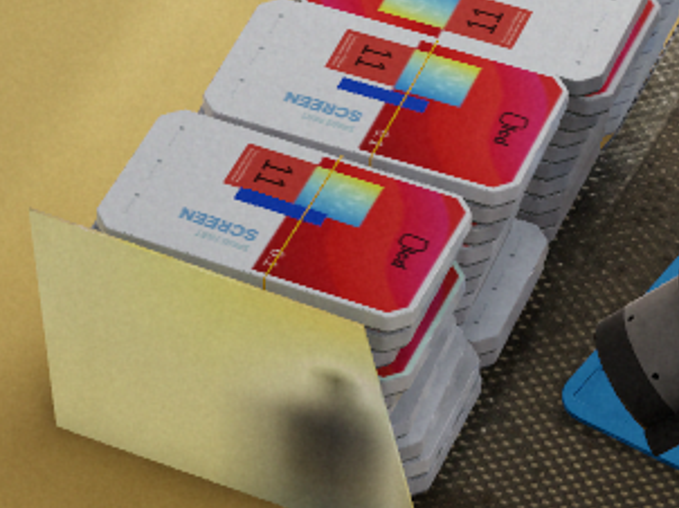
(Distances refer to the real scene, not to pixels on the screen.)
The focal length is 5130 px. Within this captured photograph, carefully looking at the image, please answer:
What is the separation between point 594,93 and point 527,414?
16.4 centimetres

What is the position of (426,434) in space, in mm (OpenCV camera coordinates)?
(42, 88, 2493)

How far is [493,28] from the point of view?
8.407 ft

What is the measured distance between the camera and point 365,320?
7.960ft

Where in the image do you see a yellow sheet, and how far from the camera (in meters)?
(286, 432), 2.475 meters

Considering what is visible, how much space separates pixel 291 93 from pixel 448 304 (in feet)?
0.450

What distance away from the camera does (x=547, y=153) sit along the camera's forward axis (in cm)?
258.1

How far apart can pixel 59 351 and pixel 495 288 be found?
0.227 m

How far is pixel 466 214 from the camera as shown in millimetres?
2468

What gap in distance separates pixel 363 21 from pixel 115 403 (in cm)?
23.0

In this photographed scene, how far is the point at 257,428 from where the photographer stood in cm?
248.3

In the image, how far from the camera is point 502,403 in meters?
2.560

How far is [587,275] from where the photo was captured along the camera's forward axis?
2624mm

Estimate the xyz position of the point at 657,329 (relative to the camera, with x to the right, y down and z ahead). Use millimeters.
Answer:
(140, 33, 2256)

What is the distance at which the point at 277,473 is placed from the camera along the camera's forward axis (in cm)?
249.6
